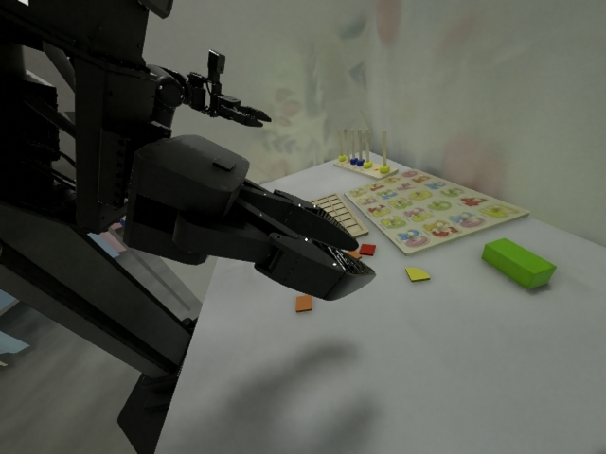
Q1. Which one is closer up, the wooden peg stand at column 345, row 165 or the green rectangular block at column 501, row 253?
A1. the green rectangular block

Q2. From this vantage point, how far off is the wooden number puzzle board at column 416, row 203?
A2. around 42.8 centimeters

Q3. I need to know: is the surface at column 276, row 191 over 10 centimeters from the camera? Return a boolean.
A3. true

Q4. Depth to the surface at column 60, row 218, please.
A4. around 11.7 centimeters

